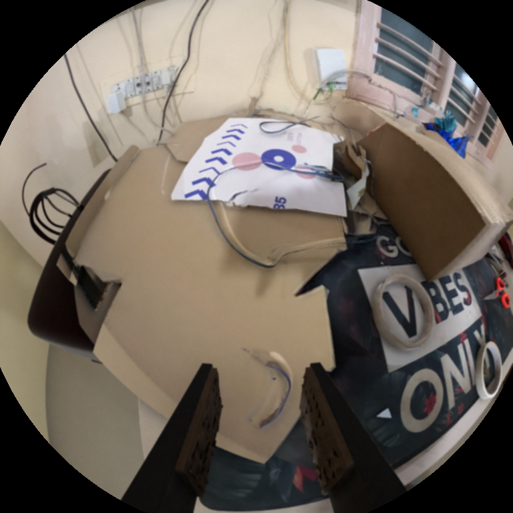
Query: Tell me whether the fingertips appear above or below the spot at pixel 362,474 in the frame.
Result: The fingertips appear above the spot at pixel 362,474 in the frame.
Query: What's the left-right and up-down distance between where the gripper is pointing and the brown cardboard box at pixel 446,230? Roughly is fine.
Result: The horizontal and vertical correction to target the brown cardboard box at pixel 446,230 is 8 inches to the right and 3 inches up.
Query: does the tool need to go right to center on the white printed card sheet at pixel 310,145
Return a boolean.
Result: true
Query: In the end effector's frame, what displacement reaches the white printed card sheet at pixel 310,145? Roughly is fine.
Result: The TCP reaches the white printed card sheet at pixel 310,145 after a tool-frame translation of 4 inches to the right, 10 inches up and 10 inches forward.
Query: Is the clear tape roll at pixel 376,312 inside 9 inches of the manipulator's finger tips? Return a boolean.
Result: true
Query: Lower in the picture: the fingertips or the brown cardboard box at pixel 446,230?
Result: The fingertips are lower in the picture.
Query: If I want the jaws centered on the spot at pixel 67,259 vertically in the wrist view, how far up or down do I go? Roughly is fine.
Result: On the wrist cam picture, the spot at pixel 67,259 is away from where the fingers aim, vertically, by 2 inches up.
